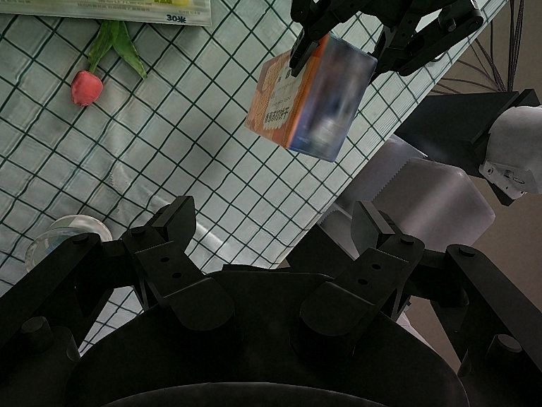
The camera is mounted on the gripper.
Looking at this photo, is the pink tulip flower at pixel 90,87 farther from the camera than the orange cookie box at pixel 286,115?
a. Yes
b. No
a. Yes
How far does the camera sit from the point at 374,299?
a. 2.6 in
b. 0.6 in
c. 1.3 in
a. 2.6 in
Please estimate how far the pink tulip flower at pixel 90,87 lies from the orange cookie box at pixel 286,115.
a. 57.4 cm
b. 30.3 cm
b. 30.3 cm
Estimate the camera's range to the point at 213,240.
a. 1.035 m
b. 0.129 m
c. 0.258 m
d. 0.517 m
d. 0.517 m
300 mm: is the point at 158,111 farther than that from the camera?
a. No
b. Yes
b. Yes
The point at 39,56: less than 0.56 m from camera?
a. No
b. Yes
b. Yes
